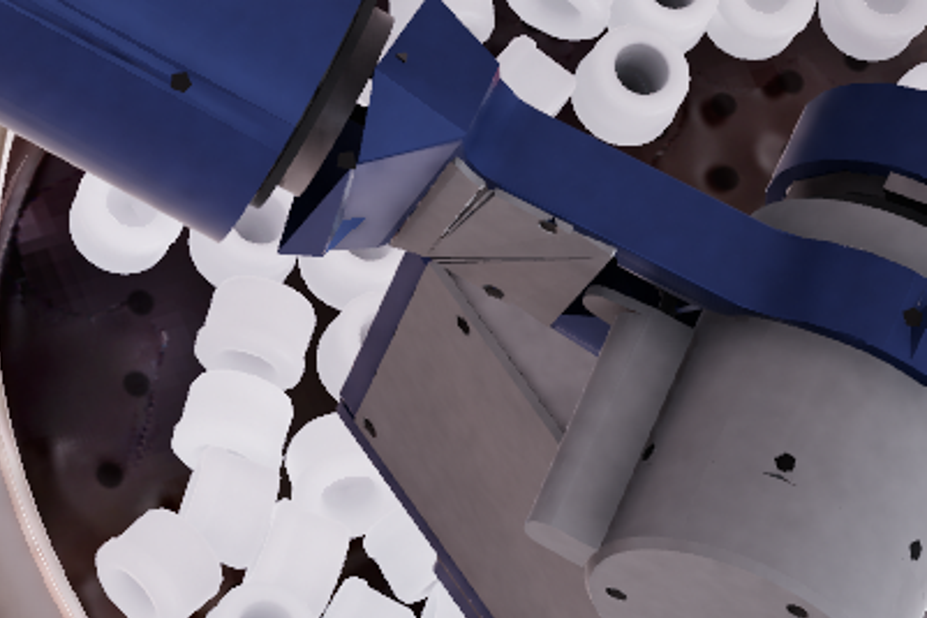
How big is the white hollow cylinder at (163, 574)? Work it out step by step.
True size ≈ 2.2 cm
Edges: (123, 532), (196, 609)
Apparent size = √((196 − 123)² + (609 − 532)²) = 106 px
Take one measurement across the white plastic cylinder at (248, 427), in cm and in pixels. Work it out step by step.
True size ≈ 2.3 cm
Edges: (183, 412), (286, 437)
Apparent size = √((286 − 183)² + (437 − 412)²) = 106 px
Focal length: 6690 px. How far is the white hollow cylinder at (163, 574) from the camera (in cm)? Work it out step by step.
Depth = focal length × true size ÷ apparent size = 6690 × 2.2 ÷ 106 = 138.8 cm
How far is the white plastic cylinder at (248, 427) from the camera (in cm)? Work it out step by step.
Depth = focal length × true size ÷ apparent size = 6690 × 2.3 ÷ 106 = 145.2 cm
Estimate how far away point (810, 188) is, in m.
1.118
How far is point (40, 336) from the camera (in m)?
1.444
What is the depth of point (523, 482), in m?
1.270
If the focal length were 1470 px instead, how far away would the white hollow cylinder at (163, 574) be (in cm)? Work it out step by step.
Depth = focal length × true size ÷ apparent size = 1470 × 2.2 ÷ 106 = 30.5 cm
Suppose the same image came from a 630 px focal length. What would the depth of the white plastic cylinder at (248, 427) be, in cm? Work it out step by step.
Depth = focal length × true size ÷ apparent size = 630 × 2.3 ÷ 106 = 13.7 cm
